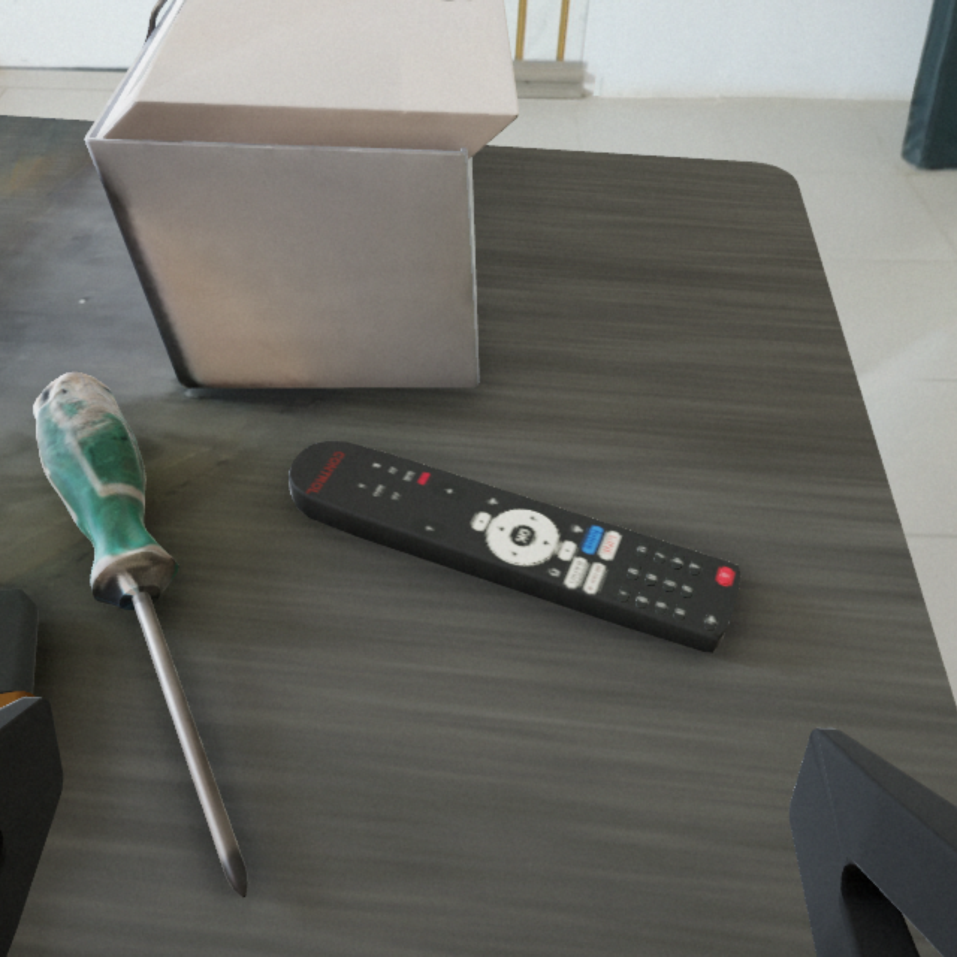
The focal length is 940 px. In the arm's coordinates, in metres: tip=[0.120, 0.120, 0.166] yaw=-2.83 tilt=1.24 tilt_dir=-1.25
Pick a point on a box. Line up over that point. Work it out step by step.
Box: at (395, 307)
Where the gripper would land: below the image
Error right in the image: about -0.031 m
Error up in the image: about 0.267 m
Image right, in the arm's axes = (cos(yaw), sin(yaw)) = (cos(-2.83), sin(-2.83)) = (-0.952, -0.307)
Image up, in the arm's axes = (-sin(yaw), cos(yaw)) = (0.307, -0.952)
Move = error right * image right + error up * image up = -0.031 * (-0.952, -0.307) + 0.267 * (0.307, -0.952) = (0.111, -0.245) m
Target = tip + move = (0.120, 0.120) + (0.111, -0.245) = (0.231, -0.125) m
Distance to move = sqrt(0.111^2 + (-0.245)^2) = 0.269 m
Lined up already (within 0.02 m)? 0.269 >= 0.02, so no
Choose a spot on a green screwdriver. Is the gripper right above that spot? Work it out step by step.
Green screwdriver: at (93, 474)
Where the gripper would land: below the image
Error right in the image: about -0.136 m
Error up in the image: about 0.185 m
Image right, in the arm's axes = (cos(yaw), sin(yaw)) = (cos(-2.83), sin(-2.83)) = (-0.952, -0.307)
Image up, in the arm's axes = (-sin(yaw), cos(yaw)) = (0.307, -0.952)
Move = error right * image right + error up * image up = -0.136 * (-0.952, -0.307) + 0.185 * (0.307, -0.952) = (0.186, -0.134) m
Target = tip + move = (0.120, 0.120) + (0.186, -0.134) = (0.306, -0.014) m
Distance to move = sqrt(0.186^2 + (-0.134)^2) = 0.229 m
Lined up (within 0.02 m)? 0.229 >= 0.02, so no
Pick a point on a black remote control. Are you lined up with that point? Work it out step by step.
Black remote control: at (361, 504)
Where the gripper would land: below the image
Error right in the image: about -0.038 m
Error up in the image: about 0.190 m
Image right, in the arm's axes = (cos(yaw), sin(yaw)) = (cos(-2.83), sin(-2.83)) = (-0.952, -0.307)
Image up, in the arm's axes = (-sin(yaw), cos(yaw)) = (0.307, -0.952)
Move = error right * image right + error up * image up = -0.038 * (-0.952, -0.307) + 0.190 * (0.307, -0.952) = (0.095, -0.169) m
Target = tip + move = (0.120, 0.120) + (0.095, -0.169) = (0.215, -0.049) m
Distance to move = sqrt(0.095^2 + (-0.169)^2) = 0.194 m
Lined up (within 0.02 m)? 0.194 >= 0.02, so no
